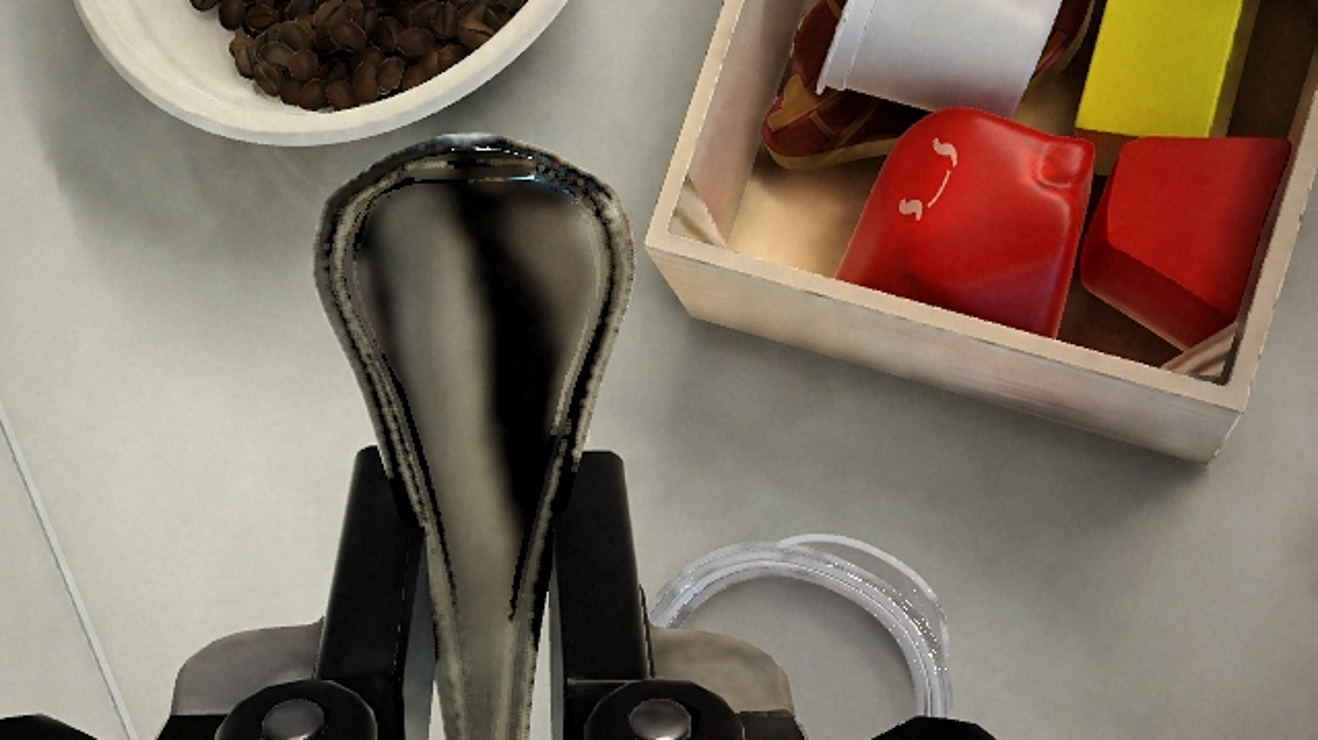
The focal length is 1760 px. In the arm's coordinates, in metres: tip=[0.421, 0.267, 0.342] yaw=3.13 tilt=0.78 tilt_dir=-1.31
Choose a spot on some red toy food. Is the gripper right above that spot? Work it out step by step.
Red toy food: at (1166, 192)
Where the gripper would land: (792, 678)
Gap right in the image ≈ 0.089 m
Gap up in the image ≈ 0.102 m
Image right, in the arm's axes = (cos(yaw), sin(yaw)) = (cos(3.13), sin(3.13)) = (-1.000, 0.012)
Image up, in the arm's axes = (-sin(yaw), cos(yaw)) = (-0.012, -1.000)
Move = gap right × image right + gap up × image up = 0.089 × (-1.000, 0.012) + 0.102 × (-0.012, -1.000) = (-0.090, -0.101) m
Goal = tip + move = (0.421, 0.267) + (-0.090, -0.101) = (0.331, 0.166) m
Distance to move = √((-0.090)² + (-0.101)²) = 0.135 m
Lined up (within 0.02 m)? 0.135 ≥ 0.02, so no
